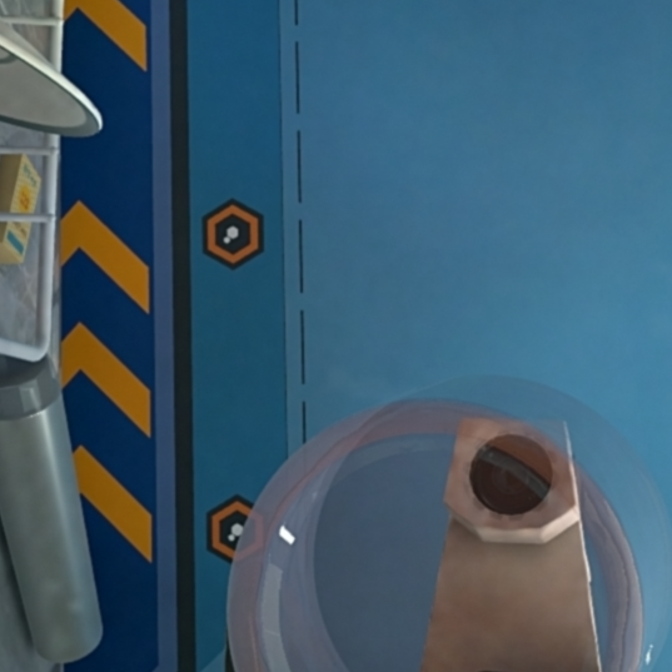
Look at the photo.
Input: The silver tube near <10, 452> is how far from the pink cup near <447, 666>, in cm?
Output: A string stretched from the pink cup near <447, 666> to the silver tube near <10, 452> would measure 51.5 centimetres.
Input: Based on this photo, what's the distance between point <228, 402> and the white plate near <9, 76>, in cm?
Output: The distance separating point <228, 402> and the white plate near <9, 76> is roughly 46.8 centimetres.
Input: Which is closest to the camera between point <19, 457> and point <228, 402>?
Output: When point <19, 457> and point <228, 402> are compared by distance to the camera, the closer is point <19, 457>.
